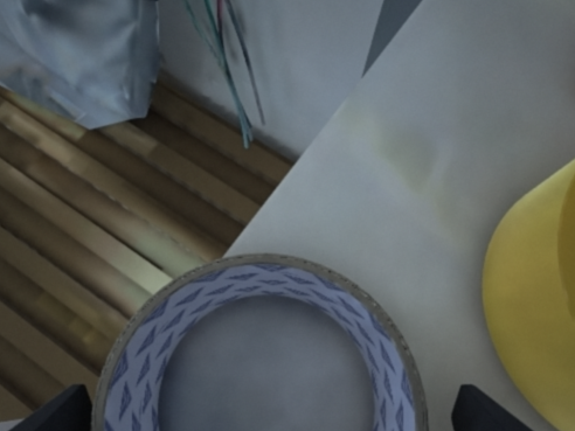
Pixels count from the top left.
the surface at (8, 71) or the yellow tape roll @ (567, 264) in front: the yellow tape roll @ (567, 264)
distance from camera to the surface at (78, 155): 68.0 centimeters
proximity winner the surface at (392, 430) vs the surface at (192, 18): the surface at (392, 430)
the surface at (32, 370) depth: 57.7 centimeters
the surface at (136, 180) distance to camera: 69.2 centimeters
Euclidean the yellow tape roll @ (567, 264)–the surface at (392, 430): 6.7 centimeters
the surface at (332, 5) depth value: 41.7 centimeters
